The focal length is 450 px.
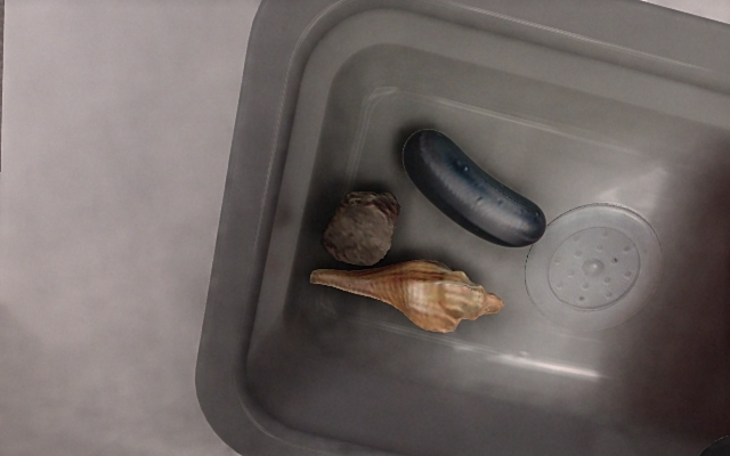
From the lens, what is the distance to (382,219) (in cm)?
18.5

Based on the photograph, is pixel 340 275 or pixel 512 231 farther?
pixel 340 275

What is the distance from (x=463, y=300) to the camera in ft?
0.608

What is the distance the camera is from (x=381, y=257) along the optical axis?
0.189 metres

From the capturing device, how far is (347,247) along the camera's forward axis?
7.35 inches

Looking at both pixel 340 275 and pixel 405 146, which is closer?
pixel 405 146

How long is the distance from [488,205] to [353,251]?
58 millimetres

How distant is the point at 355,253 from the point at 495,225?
0.058m

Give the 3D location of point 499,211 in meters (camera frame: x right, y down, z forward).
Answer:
(0.053, -0.007, 0.180)

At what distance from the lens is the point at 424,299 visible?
18.8cm

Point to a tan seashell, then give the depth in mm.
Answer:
(443, 292), 186 mm

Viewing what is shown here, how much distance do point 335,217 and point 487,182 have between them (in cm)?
6.2

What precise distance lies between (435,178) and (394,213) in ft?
0.079

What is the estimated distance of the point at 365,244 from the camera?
186mm

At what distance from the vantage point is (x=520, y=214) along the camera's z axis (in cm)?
18.1

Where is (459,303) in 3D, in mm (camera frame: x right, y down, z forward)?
(38, 31, 185)

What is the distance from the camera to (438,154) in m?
0.176

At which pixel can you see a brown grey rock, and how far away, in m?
(358, 235), 0.185 m
